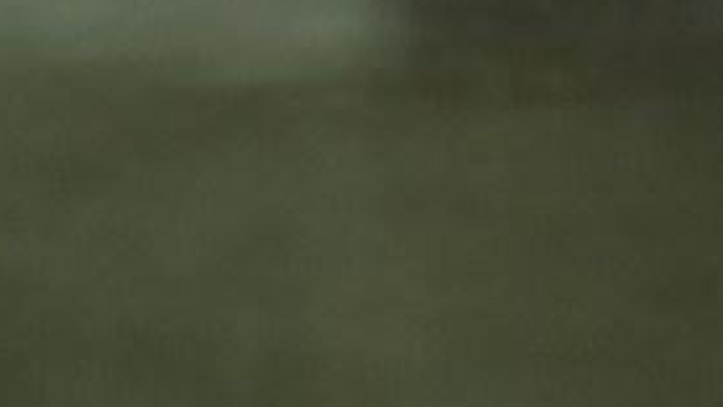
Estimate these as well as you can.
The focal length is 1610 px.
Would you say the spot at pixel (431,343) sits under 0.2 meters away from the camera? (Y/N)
N
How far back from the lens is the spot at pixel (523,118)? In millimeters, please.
482
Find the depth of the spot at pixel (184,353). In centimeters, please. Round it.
53
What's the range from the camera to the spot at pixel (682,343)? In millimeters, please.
512
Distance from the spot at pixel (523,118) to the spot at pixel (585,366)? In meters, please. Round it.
0.09
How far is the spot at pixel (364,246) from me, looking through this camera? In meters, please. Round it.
0.51
